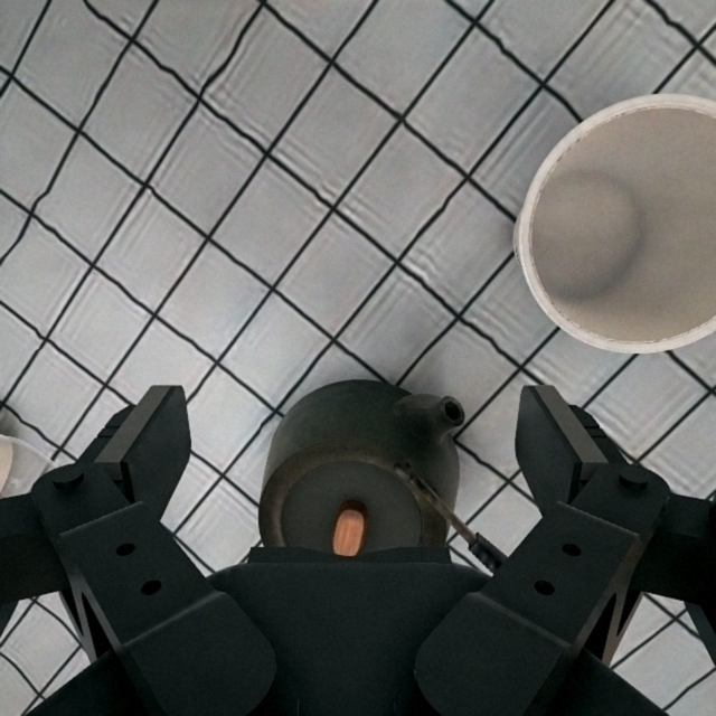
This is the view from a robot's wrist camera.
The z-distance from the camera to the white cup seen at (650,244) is 9.2 inches.
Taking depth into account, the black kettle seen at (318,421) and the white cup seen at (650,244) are 6.2 inches apart.
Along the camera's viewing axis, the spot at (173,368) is 11.3 inches out.
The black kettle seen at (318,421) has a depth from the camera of 9.7 inches.
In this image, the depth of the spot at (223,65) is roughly 9.8 inches.
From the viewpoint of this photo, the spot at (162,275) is 10.8 inches away.
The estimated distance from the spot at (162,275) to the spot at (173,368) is 1.8 inches.
